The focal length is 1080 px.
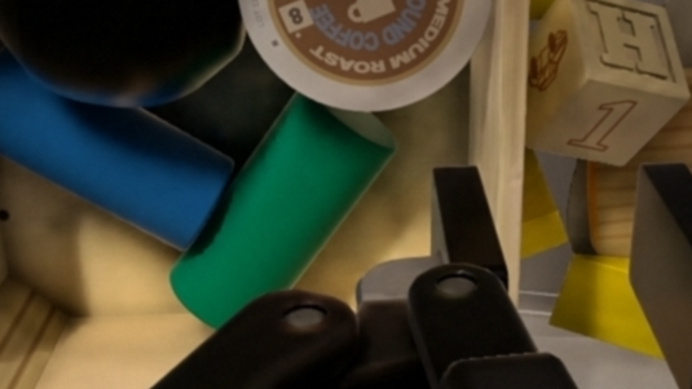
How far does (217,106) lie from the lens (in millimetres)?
270

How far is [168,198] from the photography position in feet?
0.82

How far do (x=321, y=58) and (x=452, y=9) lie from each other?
0.093ft

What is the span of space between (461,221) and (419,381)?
1.28 inches

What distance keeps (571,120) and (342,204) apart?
0.202 ft

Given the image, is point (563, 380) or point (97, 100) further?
point (97, 100)

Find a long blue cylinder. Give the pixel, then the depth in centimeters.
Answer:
[122,144], 24.9 centimeters

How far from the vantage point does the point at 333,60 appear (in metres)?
0.22

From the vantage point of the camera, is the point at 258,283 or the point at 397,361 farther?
the point at 258,283

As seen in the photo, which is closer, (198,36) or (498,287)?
(498,287)

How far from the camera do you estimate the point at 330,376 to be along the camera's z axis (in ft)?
0.38

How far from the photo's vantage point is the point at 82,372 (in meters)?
0.26

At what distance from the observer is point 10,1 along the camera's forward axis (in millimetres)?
212

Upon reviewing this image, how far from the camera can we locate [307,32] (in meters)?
0.22

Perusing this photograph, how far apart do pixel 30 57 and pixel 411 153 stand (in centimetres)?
10.0

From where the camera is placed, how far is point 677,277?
0.15 metres

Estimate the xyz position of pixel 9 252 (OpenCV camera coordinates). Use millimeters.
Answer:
(-89, 15, 285)

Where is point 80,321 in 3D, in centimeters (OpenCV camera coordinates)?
(-7.1, 3.4, 29.0)
